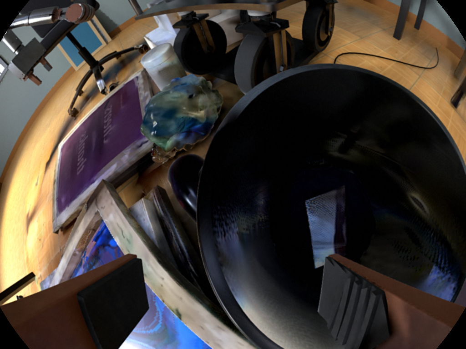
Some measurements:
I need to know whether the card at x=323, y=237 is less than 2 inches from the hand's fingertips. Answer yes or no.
No
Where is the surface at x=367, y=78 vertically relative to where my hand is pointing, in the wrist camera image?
Up 5.8 inches
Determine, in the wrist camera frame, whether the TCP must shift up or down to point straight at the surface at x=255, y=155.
Up
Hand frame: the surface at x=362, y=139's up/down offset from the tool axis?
Up 4.1 inches
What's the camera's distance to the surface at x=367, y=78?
5.1 inches
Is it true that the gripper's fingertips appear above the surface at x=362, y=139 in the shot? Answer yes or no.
No
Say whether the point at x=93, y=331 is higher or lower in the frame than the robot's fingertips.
Lower
